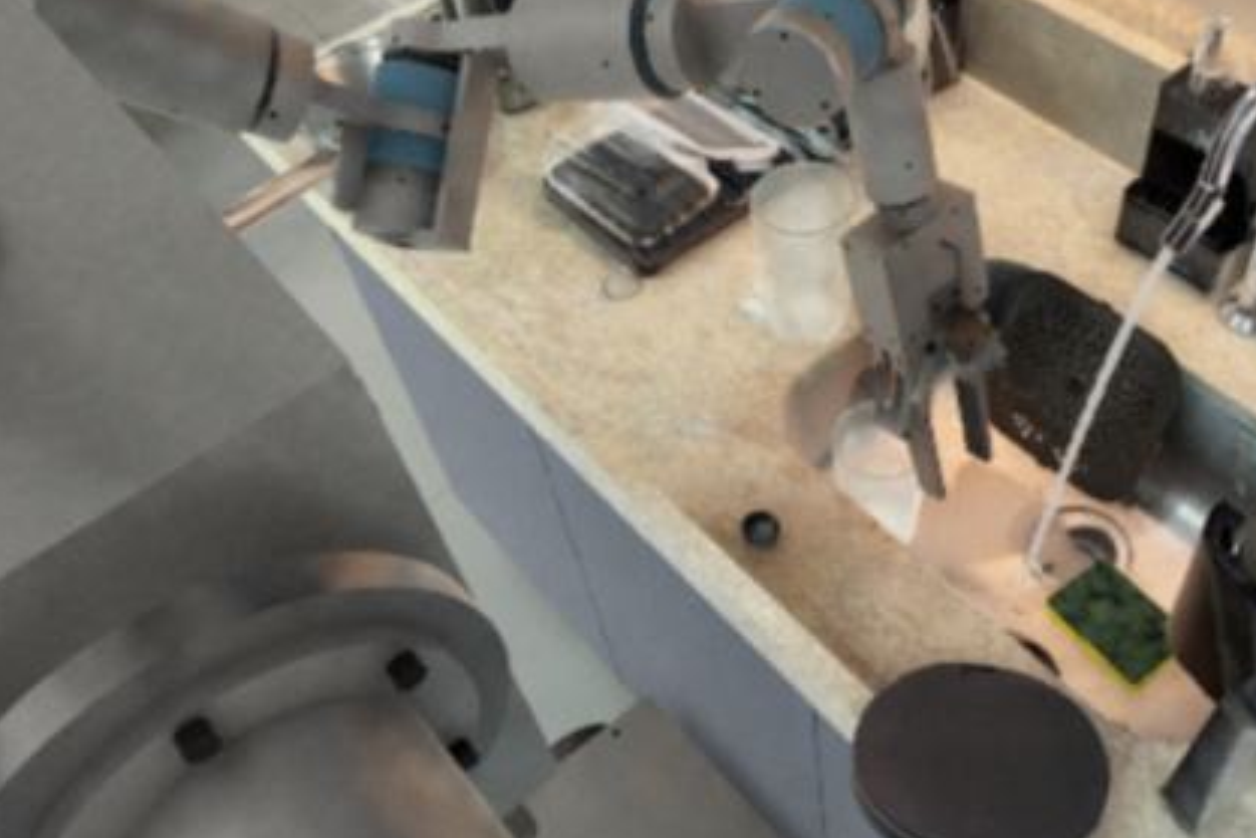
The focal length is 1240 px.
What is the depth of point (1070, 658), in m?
1.049
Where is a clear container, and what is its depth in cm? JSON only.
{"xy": [594, 170], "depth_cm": 111.9}
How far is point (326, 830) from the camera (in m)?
0.301
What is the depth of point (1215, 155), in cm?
78.1
